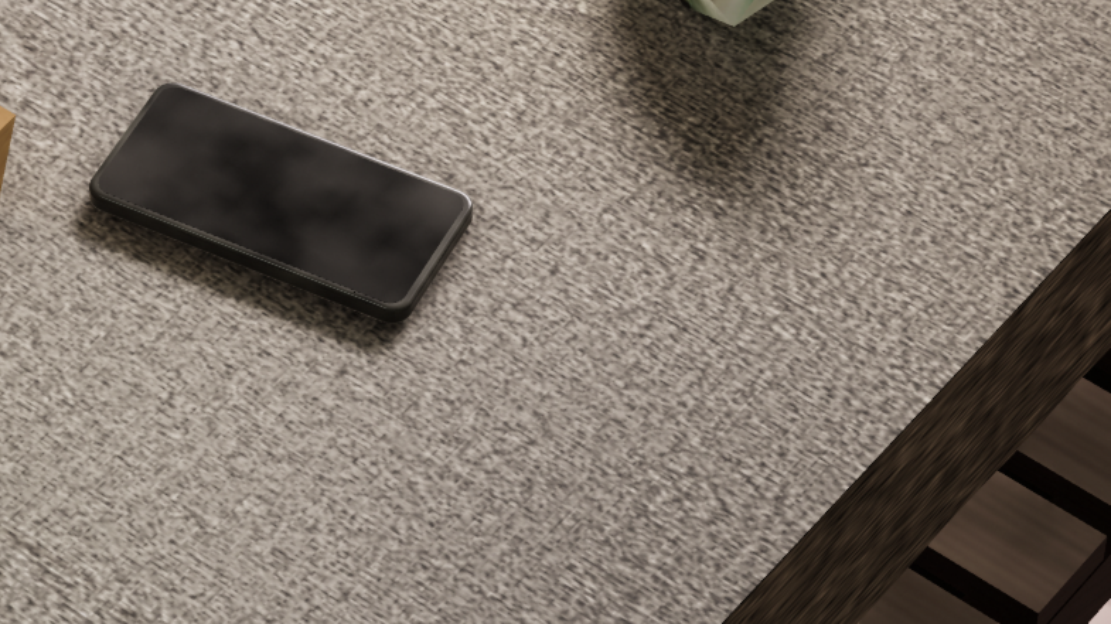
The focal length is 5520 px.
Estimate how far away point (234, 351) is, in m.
2.260
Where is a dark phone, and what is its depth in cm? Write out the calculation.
Pixel: (331, 194)
Edges: (120, 137), (442, 264)
Size in pixels = sqrt((442 - 120)**2 + (264 - 137)**2) = 346 px
True size ~ 15.1 cm
Depth = focal length * true size / size in pixels = 5520 * 15.1 / 346 = 240.9 cm
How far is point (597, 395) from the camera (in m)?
2.245
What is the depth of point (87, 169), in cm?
232.6
